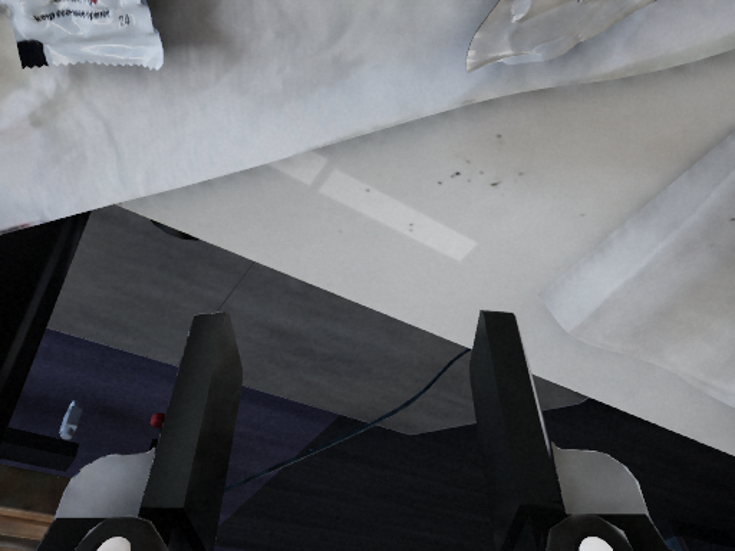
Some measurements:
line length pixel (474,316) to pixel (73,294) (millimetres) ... 1345
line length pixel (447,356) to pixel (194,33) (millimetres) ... 1583
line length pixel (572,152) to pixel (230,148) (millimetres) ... 99
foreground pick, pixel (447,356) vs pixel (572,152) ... pixel (572,152)
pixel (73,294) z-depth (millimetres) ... 1354
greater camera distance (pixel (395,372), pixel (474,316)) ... pixel (395,372)
